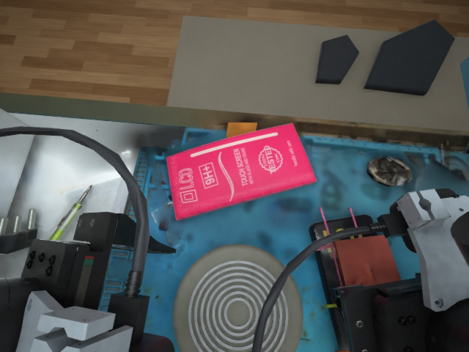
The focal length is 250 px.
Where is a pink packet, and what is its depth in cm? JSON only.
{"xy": [274, 149], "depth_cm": 31.6}
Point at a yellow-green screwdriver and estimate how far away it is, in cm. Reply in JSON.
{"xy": [67, 216], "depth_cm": 30.0}
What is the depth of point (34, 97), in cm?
35.4
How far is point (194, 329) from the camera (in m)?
0.227
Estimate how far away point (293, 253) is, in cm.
29.8
